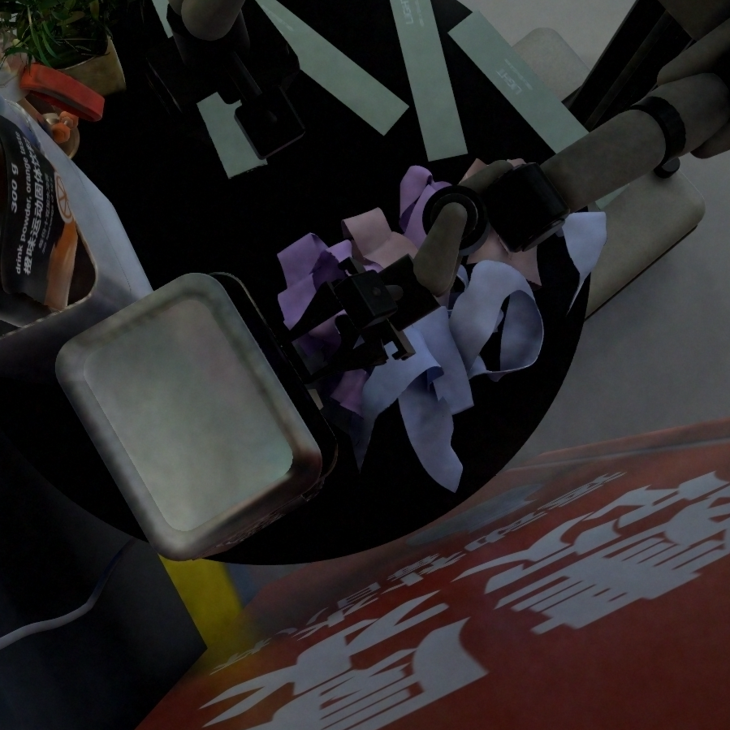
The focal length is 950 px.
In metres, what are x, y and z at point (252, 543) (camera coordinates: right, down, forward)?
(-0.130, 0.207, 1.095)

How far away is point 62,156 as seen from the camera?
3.150 feet

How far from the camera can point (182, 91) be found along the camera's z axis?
2.495 feet

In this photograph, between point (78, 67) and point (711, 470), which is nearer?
point (711, 470)

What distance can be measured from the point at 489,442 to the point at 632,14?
1.923ft

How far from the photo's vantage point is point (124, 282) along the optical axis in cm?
96.4

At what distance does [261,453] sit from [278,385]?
61mm

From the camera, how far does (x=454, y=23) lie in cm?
120.3

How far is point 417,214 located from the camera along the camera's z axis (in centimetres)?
110.2

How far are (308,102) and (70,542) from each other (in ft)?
2.109

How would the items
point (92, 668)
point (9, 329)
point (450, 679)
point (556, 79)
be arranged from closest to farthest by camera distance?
point (450, 679) → point (9, 329) → point (92, 668) → point (556, 79)

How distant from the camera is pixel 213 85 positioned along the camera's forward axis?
76.0 centimetres

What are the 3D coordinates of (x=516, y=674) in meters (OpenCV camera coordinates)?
(0.060, 0.122, 0.373)

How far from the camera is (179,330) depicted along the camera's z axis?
83.9 cm

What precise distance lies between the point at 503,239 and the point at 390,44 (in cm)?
45.7

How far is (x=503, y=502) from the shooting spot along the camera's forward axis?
1.166 metres

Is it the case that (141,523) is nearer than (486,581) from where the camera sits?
No
